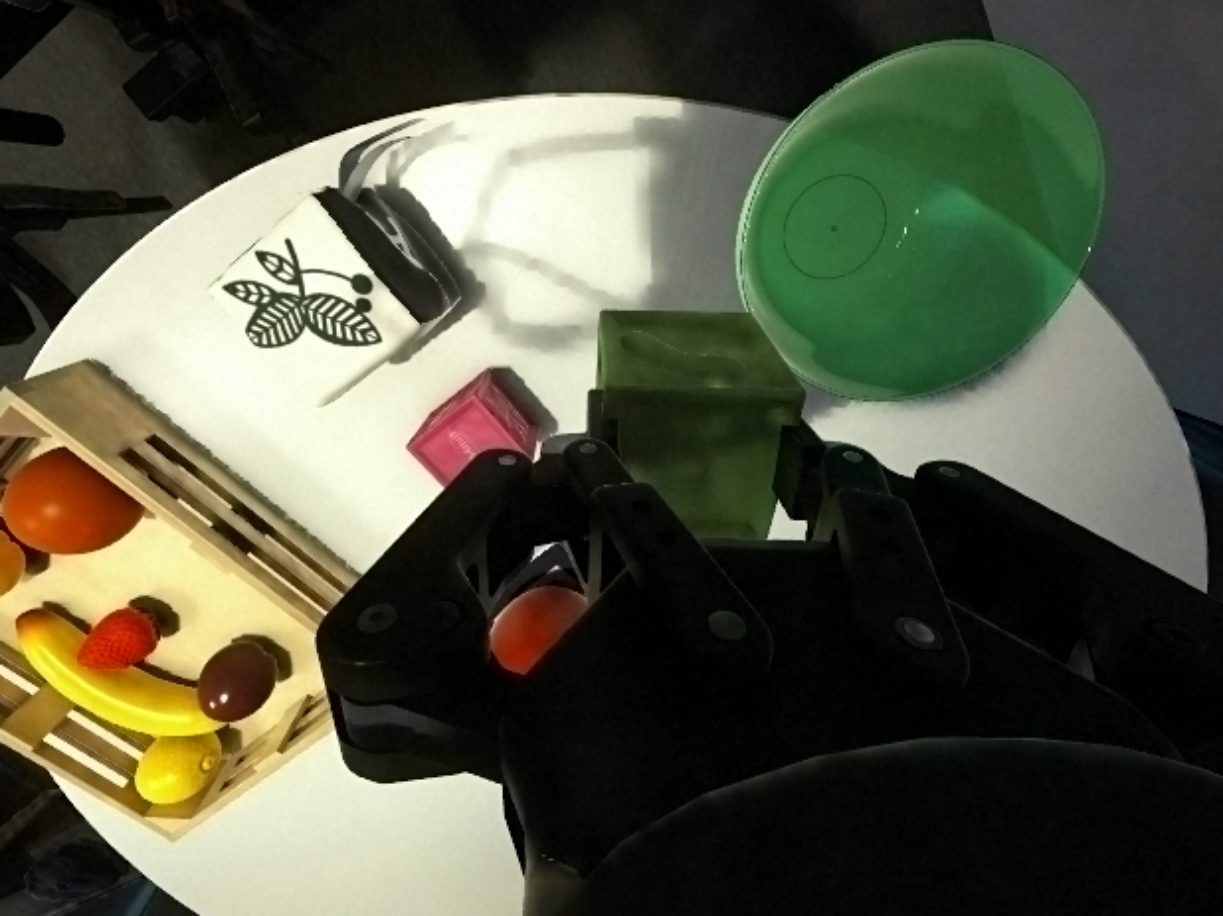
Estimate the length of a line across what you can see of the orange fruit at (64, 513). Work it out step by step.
Real size: about 5.6 cm
Opposite edges: (38, 549), (97, 471)
Apparent size = sqrt((97 - 38)^2 + (549 - 471)^2) = 98 px
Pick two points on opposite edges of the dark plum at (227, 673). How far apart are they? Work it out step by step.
Real size: about 5.4 cm
Opposite edges: (210, 656), (260, 706)
Apparent size = sqrt((260 - 210)^2 + (706 - 656)^2) = 71 px
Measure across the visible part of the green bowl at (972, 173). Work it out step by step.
Real size: about 14.9 cm
Opposite edges: (829, 91), (1022, 346)
Apparent size = sqrt((1022 - 829)^2 + (346 - 91)^2) = 320 px
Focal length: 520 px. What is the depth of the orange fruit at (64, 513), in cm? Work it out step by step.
Depth = focal length * real size / apparent size = 520 * 5.6 / 98 = 29.7 cm
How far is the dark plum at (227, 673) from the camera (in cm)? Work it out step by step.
Depth = focal length * real size / apparent size = 520 * 5.4 / 71 = 39.5 cm
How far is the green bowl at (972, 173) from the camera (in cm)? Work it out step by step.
Depth = focal length * real size / apparent size = 520 * 14.9 / 320 = 24.2 cm
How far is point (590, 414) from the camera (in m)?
0.144
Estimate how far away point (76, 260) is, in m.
1.064
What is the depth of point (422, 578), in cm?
8.2
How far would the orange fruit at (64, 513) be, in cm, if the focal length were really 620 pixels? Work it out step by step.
Depth = focal length * real size / apparent size = 620 * 5.6 / 98 = 35.4 cm
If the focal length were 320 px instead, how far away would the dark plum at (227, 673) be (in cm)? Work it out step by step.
Depth = focal length * real size / apparent size = 320 * 5.4 / 71 = 24.3 cm
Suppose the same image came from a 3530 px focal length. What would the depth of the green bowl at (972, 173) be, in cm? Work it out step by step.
Depth = focal length * real size / apparent size = 3530 * 14.9 / 320 = 164.4 cm
